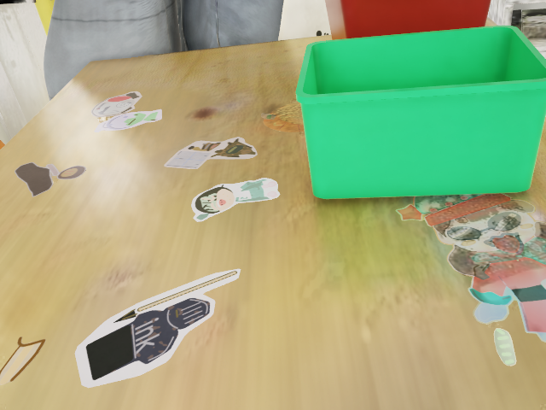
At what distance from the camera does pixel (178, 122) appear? Pixel (178, 122) sits about 47.8cm away.
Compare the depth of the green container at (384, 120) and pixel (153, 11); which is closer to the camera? Should be the green container at (384, 120).
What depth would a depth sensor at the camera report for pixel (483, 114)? It's roughly 29.1cm from the lens.
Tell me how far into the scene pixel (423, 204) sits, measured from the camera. 32.4cm from the camera.
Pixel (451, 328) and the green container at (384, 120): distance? The distance is about 12.2cm.
